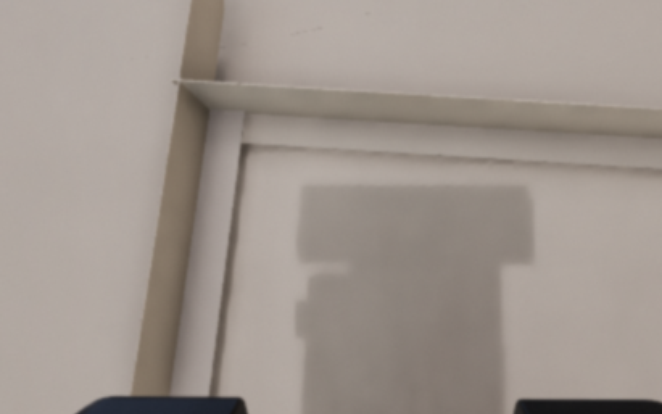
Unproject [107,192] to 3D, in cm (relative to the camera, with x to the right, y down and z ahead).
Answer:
(-9.6, -0.6, 18.6)

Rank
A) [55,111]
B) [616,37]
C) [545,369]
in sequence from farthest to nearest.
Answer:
[55,111]
[616,37]
[545,369]

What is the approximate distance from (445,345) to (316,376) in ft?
0.175

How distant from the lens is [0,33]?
0.686 feet

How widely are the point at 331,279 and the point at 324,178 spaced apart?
0.143 feet

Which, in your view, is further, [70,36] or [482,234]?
[70,36]

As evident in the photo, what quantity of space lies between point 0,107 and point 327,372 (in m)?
0.190

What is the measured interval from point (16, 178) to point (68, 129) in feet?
0.099

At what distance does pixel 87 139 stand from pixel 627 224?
0.239m

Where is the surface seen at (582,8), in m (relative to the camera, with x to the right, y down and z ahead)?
(0.118, -0.092, 0.170)

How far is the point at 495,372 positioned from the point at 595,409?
0.389 feet

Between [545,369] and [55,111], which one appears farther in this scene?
[55,111]

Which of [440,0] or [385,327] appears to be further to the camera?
[440,0]

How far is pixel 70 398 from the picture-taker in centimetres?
17.2

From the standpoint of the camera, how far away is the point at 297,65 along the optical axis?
0.607 feet

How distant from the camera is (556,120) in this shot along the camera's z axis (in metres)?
0.145

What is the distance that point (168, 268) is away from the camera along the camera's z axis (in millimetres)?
153

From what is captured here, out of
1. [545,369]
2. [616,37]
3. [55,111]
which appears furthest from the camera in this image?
[55,111]

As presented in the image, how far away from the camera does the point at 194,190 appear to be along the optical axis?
0.554ft

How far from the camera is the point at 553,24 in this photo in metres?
0.171

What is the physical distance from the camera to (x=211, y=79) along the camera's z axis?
0.179m

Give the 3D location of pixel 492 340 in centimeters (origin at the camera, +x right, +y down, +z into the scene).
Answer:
(6.6, 5.5, 14.8)

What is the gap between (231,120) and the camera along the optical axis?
0.176 m
